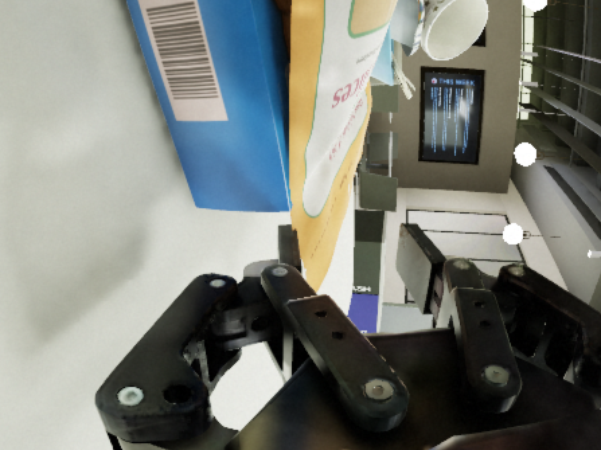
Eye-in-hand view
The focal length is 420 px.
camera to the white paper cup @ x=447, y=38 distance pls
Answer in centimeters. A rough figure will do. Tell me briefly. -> Depth: 43 cm.
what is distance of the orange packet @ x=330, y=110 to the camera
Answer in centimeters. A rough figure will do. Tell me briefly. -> The depth is 15 cm.
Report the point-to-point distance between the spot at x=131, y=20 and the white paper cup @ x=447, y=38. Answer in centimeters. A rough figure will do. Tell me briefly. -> I get 42 cm.
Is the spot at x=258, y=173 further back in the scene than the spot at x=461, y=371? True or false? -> True
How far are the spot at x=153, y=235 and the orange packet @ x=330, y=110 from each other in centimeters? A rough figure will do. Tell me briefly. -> That's roughly 8 cm.
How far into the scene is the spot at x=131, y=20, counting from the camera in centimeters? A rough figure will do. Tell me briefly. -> About 11 cm.
